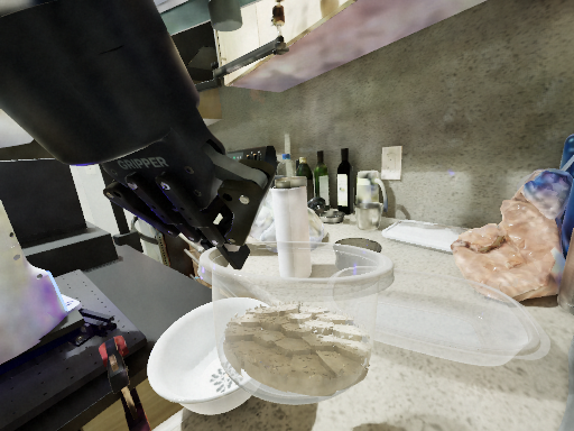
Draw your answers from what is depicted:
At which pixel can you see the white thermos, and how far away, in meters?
(293, 207), 0.445 meters

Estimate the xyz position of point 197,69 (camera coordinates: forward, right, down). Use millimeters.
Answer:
(1387, -552, -907)

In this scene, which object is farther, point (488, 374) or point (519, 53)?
point (519, 53)

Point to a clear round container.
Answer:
(312, 351)

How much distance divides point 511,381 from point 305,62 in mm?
945

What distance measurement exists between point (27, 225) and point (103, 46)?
0.934 meters

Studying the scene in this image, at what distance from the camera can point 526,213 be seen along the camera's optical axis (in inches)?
16.49

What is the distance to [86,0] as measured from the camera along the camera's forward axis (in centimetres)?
6.9

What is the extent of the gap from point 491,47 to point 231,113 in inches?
56.49

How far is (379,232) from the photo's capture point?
0.717 metres

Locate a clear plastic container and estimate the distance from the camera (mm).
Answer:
(494,318), 319 mm

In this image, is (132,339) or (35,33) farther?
(132,339)

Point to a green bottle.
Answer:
(321, 179)

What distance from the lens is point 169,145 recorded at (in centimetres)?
10.6

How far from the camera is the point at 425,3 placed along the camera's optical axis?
20.93 inches

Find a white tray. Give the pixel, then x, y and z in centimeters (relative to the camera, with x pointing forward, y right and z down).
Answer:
(410, 229), at (67.0, 37.1, 4.2)

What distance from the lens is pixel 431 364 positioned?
0.277 metres

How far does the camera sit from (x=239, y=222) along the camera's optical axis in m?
0.133

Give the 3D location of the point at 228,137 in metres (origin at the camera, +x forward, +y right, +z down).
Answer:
(1.737, -0.457, -0.605)

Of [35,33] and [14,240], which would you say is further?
[14,240]

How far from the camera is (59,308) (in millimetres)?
369

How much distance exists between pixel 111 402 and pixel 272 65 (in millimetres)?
962
